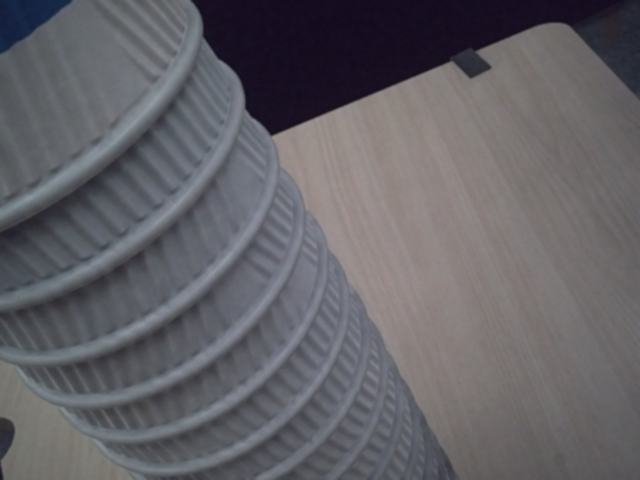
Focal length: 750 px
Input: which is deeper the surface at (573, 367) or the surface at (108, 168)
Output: The surface at (573, 367).
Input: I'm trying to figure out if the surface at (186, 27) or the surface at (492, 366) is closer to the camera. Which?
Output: The surface at (186, 27).
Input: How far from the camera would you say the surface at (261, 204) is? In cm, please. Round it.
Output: 15 centimetres.
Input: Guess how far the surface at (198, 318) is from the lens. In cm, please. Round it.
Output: 15 centimetres.
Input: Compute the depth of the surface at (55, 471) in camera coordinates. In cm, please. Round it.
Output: 48 centimetres.
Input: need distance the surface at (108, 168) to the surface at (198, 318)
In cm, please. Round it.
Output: 4 centimetres.
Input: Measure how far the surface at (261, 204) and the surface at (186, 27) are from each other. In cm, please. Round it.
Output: 4 centimetres.
